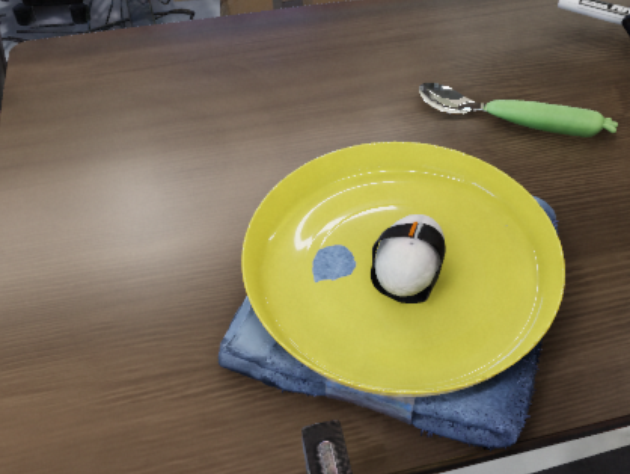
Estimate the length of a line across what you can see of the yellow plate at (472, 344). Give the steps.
Real size ≈ 18.4 cm
Edges: (242, 269), (564, 269)
Size in the image = 564 - 242 = 322 px
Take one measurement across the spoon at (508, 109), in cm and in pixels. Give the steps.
Real size ≈ 14.9 cm
Edges: (419, 94), (616, 129)
Size in the image = √((616 - 419)² + (129 - 94)²) = 200 px
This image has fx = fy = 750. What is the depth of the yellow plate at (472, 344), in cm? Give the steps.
Distance = focal length × real size / size in the image = 750 × 18.4 / 322 = 42.9 cm
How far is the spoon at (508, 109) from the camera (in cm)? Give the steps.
Distance = focal length × real size / size in the image = 750 × 14.9 / 200 = 55.9 cm
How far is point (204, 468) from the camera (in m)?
0.380
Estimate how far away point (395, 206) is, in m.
0.474
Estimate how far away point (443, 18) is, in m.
0.685
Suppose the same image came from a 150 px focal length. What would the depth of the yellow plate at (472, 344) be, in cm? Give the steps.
Distance = focal length × real size / size in the image = 150 × 18.4 / 322 = 8.6 cm
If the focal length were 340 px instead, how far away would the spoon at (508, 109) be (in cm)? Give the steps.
Distance = focal length × real size / size in the image = 340 × 14.9 / 200 = 25.3 cm
